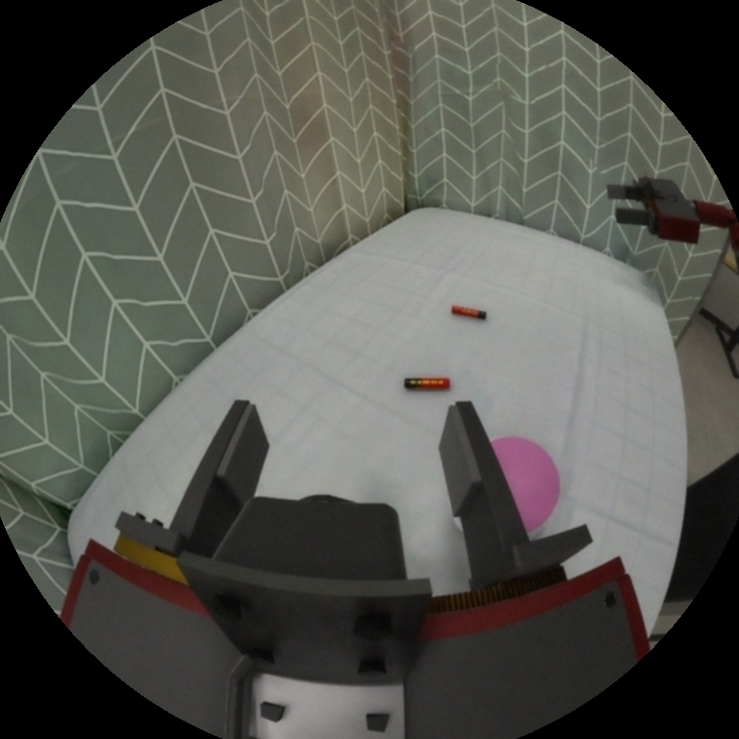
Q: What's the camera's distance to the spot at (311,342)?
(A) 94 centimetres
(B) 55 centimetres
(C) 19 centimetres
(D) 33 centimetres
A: (D) 33 centimetres
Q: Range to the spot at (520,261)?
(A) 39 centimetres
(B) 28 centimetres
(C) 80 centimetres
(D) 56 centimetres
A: (A) 39 centimetres
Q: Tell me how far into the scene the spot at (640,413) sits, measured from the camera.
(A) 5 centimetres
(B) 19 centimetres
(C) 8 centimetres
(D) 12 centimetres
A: (B) 19 centimetres
